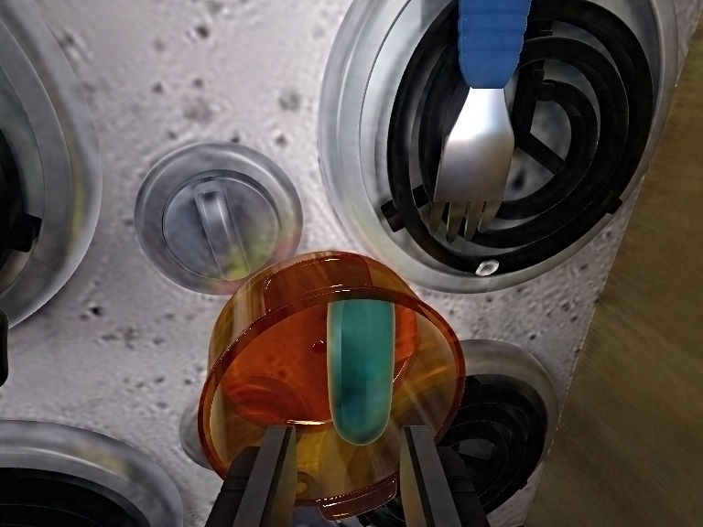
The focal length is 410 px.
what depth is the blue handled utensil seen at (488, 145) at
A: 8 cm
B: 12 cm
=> B
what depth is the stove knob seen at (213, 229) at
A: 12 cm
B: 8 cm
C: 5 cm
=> A
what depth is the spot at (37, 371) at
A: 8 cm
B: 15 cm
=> B
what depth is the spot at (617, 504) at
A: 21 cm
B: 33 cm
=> A
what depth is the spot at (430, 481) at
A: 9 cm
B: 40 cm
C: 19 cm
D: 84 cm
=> A
